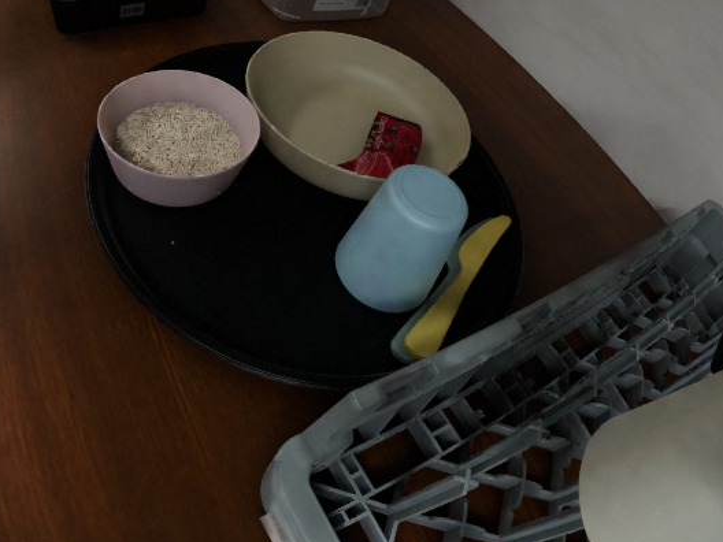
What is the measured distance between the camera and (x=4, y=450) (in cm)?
24.2

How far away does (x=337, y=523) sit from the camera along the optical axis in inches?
11.18

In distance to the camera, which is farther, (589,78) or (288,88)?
(589,78)

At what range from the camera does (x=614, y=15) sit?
0.57 metres

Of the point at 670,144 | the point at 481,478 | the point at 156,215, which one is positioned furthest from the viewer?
the point at 670,144

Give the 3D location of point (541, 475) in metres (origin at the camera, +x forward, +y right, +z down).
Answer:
(0.352, 0.130, 0.145)

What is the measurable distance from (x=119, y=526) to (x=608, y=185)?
60.0cm

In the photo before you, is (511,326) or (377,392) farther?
(511,326)

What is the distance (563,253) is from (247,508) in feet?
1.20

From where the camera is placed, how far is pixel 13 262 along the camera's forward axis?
0.30 meters

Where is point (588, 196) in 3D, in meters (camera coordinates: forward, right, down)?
(0.567, 0.256, -0.079)

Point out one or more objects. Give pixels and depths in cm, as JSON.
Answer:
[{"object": "yellow knife", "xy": [432, 326], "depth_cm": 37.0}, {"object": "pink dish", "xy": [193, 82], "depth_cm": 39.5}, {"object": "light blue cup", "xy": [421, 204], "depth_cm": 32.9}, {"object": "gray dishwasher rack", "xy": [693, 303], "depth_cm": 36.7}, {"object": "white cup", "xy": [659, 487], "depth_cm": 15.3}]

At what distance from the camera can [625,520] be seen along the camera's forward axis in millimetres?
163

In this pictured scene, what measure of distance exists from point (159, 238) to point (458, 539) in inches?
10.72

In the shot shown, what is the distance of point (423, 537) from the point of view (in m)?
0.30

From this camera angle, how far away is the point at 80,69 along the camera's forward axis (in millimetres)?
426

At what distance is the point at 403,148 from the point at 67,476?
0.35 m

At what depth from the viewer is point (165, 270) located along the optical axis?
34.0 centimetres
